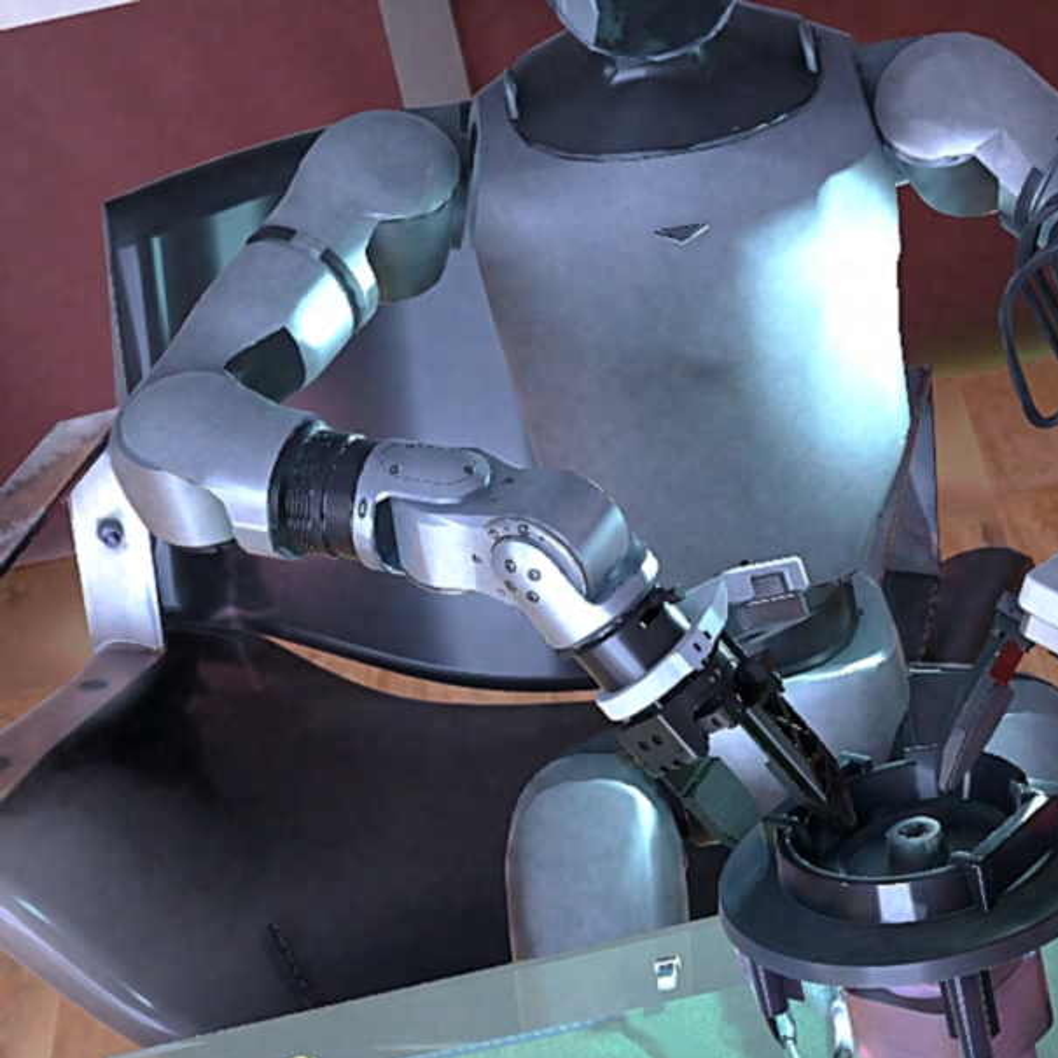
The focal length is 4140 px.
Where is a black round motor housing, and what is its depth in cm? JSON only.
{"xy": [976, 917], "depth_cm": 177.6}
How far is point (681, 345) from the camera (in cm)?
201.2
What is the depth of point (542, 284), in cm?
200.1
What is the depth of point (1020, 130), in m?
1.959
